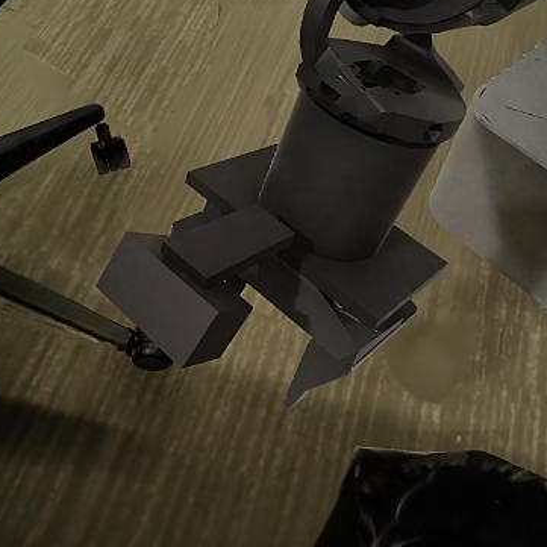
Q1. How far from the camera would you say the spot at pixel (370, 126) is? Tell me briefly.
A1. Approximately 0.191 m.

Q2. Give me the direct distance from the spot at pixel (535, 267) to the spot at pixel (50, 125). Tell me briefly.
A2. My estimate is 0.692 m.

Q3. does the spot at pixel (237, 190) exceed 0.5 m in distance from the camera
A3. No

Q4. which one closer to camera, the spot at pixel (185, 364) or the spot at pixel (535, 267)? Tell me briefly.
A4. The spot at pixel (185, 364) is in front.

